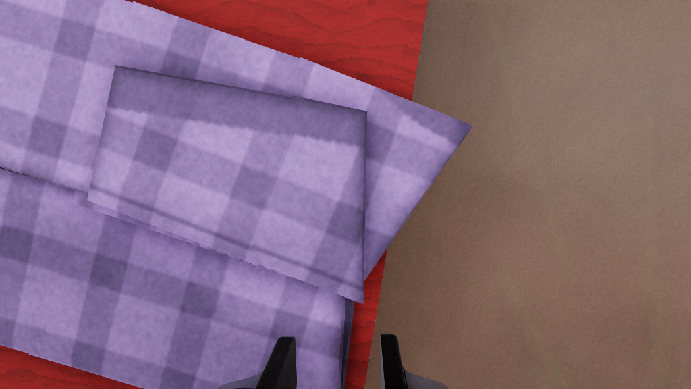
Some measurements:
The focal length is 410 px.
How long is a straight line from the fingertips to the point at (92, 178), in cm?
Approx. 11.8 centimetres.
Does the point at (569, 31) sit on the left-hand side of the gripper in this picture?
No.
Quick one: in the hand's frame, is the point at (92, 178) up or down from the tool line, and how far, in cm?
6.8 centimetres up.
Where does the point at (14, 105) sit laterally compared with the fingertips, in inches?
5.1 inches to the left.
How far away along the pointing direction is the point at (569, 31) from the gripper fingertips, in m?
Approx. 0.107 metres.
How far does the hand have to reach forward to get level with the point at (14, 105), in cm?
Approx. 1.1 centimetres.
